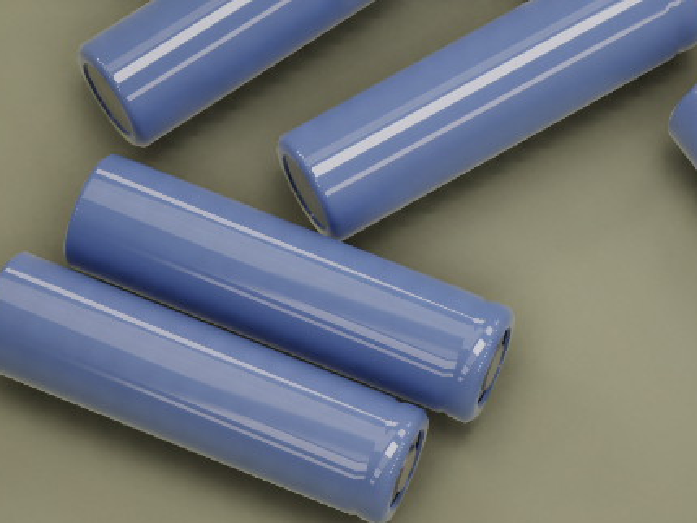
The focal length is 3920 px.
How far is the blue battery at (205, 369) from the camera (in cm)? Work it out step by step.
Real size ≈ 1.8 cm
Opposite edges: (176, 444), (222, 329)
Size in pixels = √((222 − 176)² + (444 − 329)²) = 124 px
Distance from the camera = focal length × real size / size in pixels = 3920 × 1.8 / 124 = 56.9 cm
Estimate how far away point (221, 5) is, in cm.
58.2
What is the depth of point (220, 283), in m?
0.57
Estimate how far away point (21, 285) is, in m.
0.56
